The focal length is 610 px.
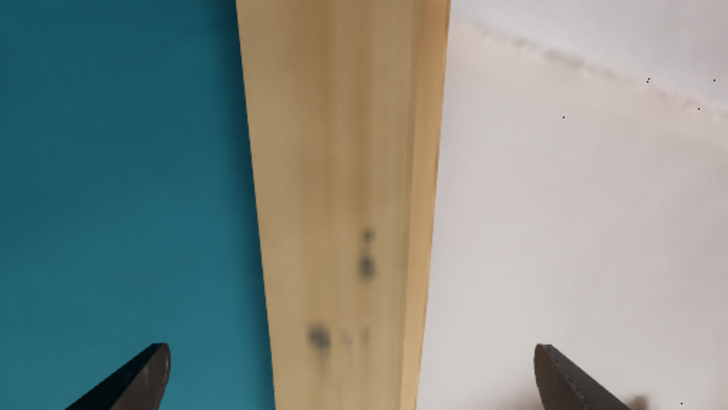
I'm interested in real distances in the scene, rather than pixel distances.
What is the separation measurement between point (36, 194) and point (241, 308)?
0.060m

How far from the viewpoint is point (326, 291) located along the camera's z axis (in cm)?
13.6

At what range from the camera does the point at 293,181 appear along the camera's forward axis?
121 millimetres

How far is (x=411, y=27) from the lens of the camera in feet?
0.357

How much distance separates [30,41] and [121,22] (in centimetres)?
1.9

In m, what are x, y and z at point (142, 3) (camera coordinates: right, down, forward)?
(-0.046, -0.042, 0.127)

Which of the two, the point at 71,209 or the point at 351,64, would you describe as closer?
the point at 351,64

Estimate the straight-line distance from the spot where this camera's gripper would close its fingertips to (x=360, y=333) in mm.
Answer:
28

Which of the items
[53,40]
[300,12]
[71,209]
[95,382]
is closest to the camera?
[300,12]

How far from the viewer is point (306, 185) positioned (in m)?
0.122

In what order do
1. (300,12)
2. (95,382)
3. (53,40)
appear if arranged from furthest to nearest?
(95,382) > (53,40) > (300,12)

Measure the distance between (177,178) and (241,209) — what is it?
0.058 ft

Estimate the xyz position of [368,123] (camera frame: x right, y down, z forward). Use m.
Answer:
(0.001, -0.016, 0.117)

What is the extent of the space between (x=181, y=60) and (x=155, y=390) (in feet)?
0.230

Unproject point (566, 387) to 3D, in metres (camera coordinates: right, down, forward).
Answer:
(0.032, 0.029, 0.096)

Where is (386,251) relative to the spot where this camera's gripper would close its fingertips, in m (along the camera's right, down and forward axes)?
(0.007, -0.017, 0.016)

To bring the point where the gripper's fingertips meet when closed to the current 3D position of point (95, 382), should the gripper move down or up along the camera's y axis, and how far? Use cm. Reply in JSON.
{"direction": "down", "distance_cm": 2.5}

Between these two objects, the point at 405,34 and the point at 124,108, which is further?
the point at 124,108

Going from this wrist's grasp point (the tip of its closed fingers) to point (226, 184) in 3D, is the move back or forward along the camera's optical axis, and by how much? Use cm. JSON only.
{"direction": "forward", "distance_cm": 3.4}

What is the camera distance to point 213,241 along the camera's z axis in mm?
159

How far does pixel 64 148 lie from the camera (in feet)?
0.462

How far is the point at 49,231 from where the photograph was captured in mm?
151

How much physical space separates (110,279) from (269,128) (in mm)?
75

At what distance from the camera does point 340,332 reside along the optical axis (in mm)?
143

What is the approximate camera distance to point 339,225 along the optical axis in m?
0.128

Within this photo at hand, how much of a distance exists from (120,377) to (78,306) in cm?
7.7

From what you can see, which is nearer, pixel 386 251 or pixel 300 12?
pixel 300 12
